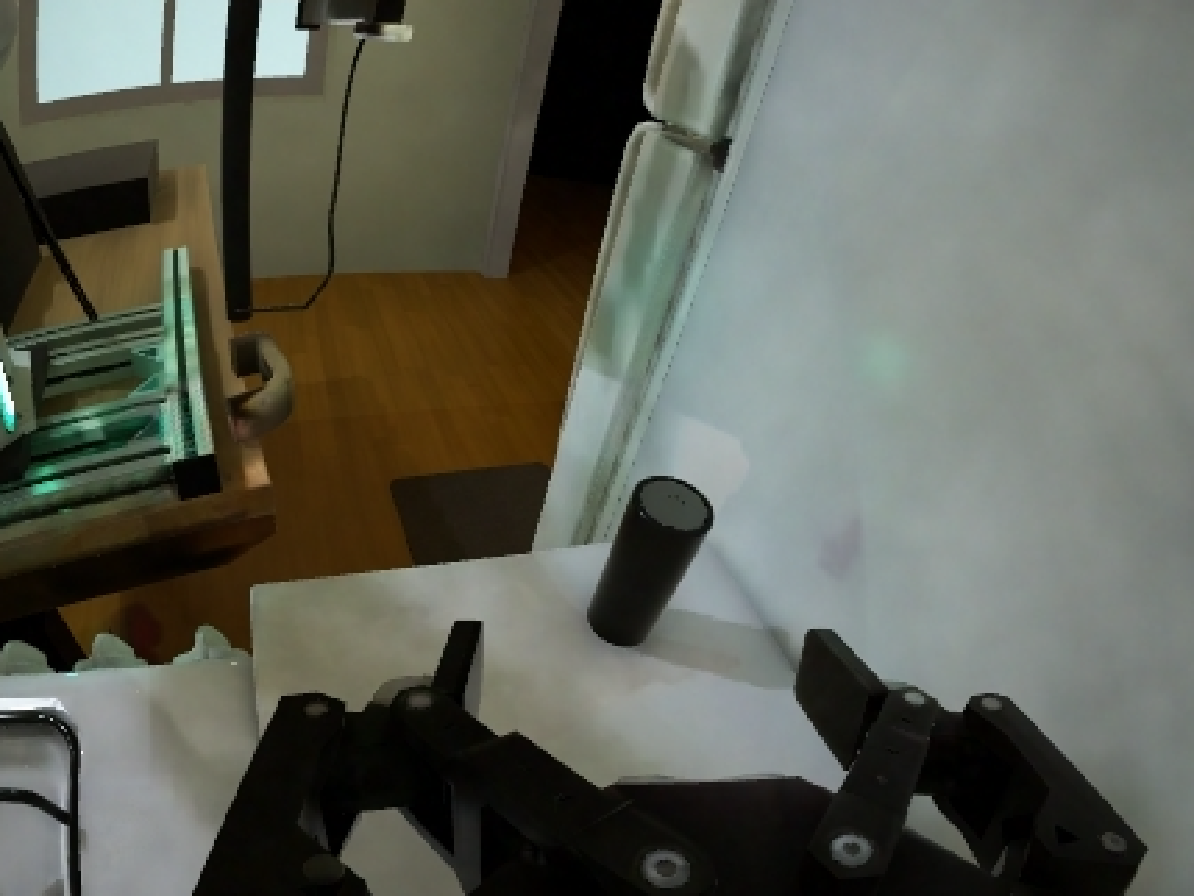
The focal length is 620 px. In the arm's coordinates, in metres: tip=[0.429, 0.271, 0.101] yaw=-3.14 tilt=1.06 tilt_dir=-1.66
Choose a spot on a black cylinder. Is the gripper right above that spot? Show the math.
Black cylinder: pixel (663, 518)
Spot straight below the gripper: (548, 796)
Error right in the picture ≈ 0.032 m
Error up in the picture ≈ 0.095 m
Picture right, in the arm's axes = (cos(yaw), sin(yaw)) = (cos(-3.14), sin(-3.14)) = (-1.000, -0.002)
Picture up, in the arm's axes = (-sin(yaw), cos(yaw)) = (0.002, -1.000)
Move = error right × picture right + error up × picture up = 0.032 × (-1.000, -0.002) + 0.095 × (0.002, -1.000) = (-0.032, -0.095) m
Goal = tip + move = (0.429, 0.271) + (-0.032, -0.095) = (0.397, 0.176) m
Distance to move = √((-0.032)² + (-0.095)²) = 0.100 m
Lined up (within 0.02 m)? 0.100 ≥ 0.02, so no
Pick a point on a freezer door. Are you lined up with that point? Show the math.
Freezer door: pixel (697, 79)
Spot straight below the gripper: (548, 796)
Error right in the picture ≈ 0.037 m
Error up in the picture ≈ 0.318 m
Picture right, in the arm's axes = (cos(yaw), sin(yaw)) = (cos(-3.14), sin(-3.14)) = (-1.000, -0.002)
Picture up, in the arm's axes = (-sin(yaw), cos(yaw)) = (0.002, -1.000)
Move = error right × picture right + error up × picture up = 0.037 × (-1.000, -0.002) + 0.318 × (0.002, -1.000) = (-0.036, -0.318) m
Goal = tip + move = (0.429, 0.271) + (-0.036, -0.318) = (0.393, -0.047) m
Distance to move = √((-0.036)² + (-0.318)²) = 0.320 m
Lined up (within 0.02 m)? 0.320 ≥ 0.02, so no
